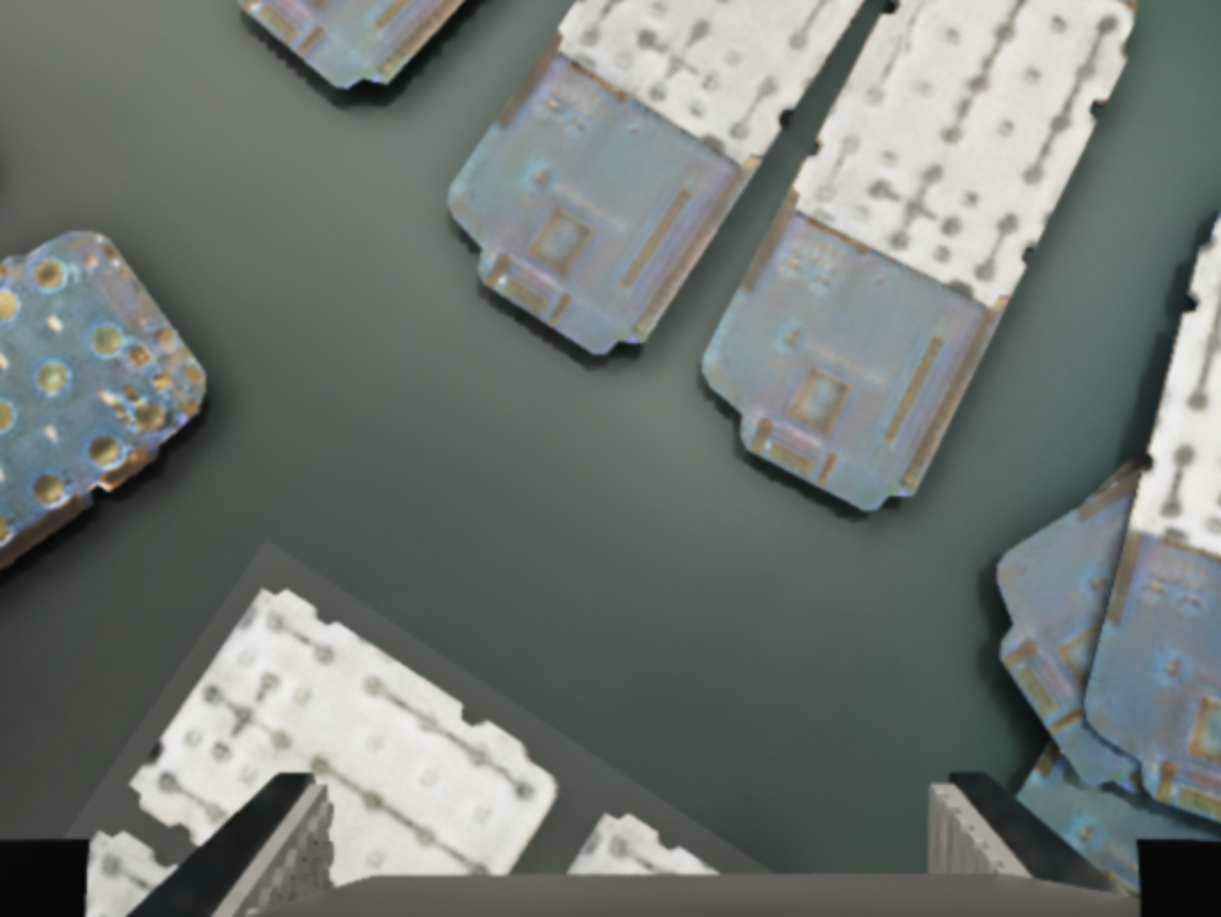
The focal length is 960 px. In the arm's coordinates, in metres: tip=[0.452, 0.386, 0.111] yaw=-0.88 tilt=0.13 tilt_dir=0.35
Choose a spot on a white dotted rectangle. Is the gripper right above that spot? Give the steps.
White dotted rectangle: at (970, 42)
Going straight down, the gripper lands at: (612, 727)
Error right in the image ≈ 0.072 m
Error up in the image ≈ 0.139 m
Image right, in the arm's axes = (cos(yaw), sin(yaw)) = (cos(-0.88), sin(-0.88)) = (0.637, -0.771)
Image up, in the arm's axes = (-sin(yaw), cos(yaw)) = (0.771, 0.637)
Move = error right · image right + error up · image up = 0.072 · (0.637, -0.771) + 0.139 · (0.771, 0.637) = (0.153, 0.033) m
Goal = tip + move = (0.452, 0.386) + (0.153, 0.033) = (0.605, 0.419) m
Distance to move = √(0.153² + 0.033²) = 0.157 m
Lined up (within 0.02 m)? 0.157 ≥ 0.02, so no
